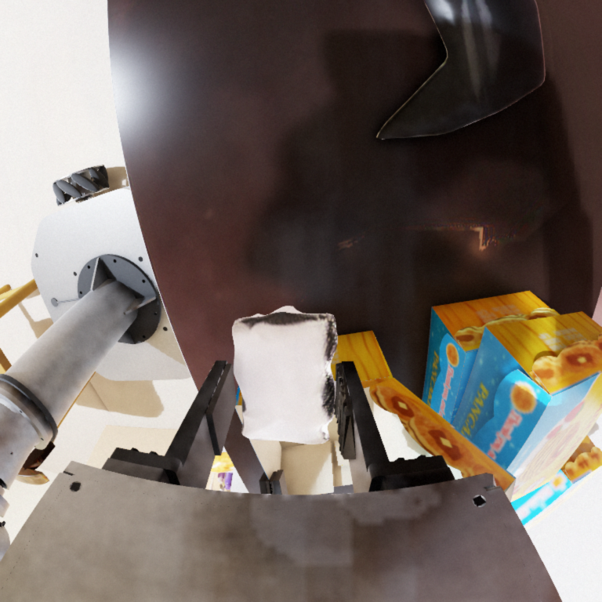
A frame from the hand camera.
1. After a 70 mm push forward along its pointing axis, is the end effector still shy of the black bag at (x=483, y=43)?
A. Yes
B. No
B
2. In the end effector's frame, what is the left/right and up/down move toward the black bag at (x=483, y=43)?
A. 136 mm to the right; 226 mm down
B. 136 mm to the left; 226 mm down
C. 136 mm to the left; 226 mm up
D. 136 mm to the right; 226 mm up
D
